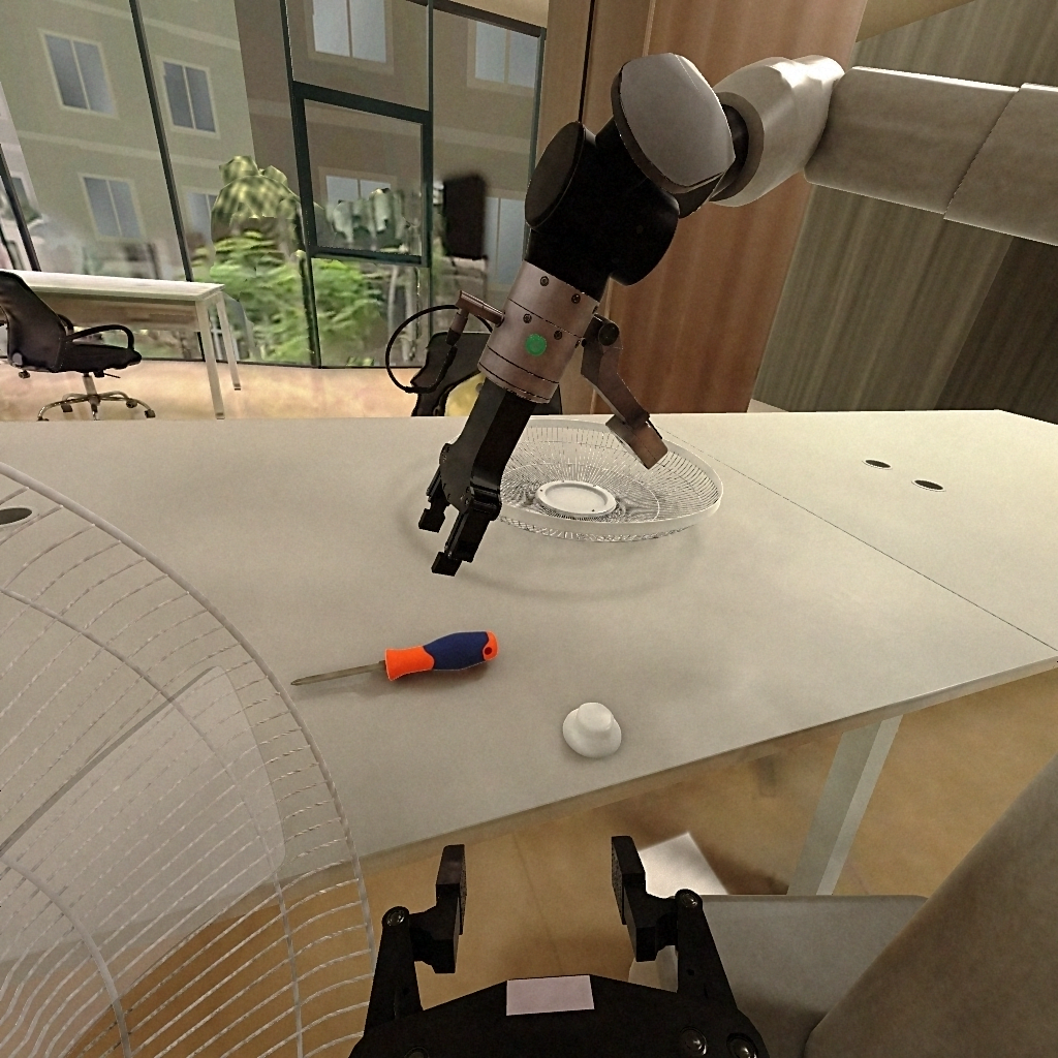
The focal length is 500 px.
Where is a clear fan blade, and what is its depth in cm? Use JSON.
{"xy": [172, 843], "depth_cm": 16.4}
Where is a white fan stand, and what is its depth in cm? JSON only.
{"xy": [201, 600], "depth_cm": 21.3}
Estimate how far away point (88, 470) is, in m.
0.80
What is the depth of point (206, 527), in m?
0.68
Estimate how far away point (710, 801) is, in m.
1.22
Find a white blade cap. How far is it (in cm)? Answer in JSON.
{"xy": [600, 732], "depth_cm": 41.7}
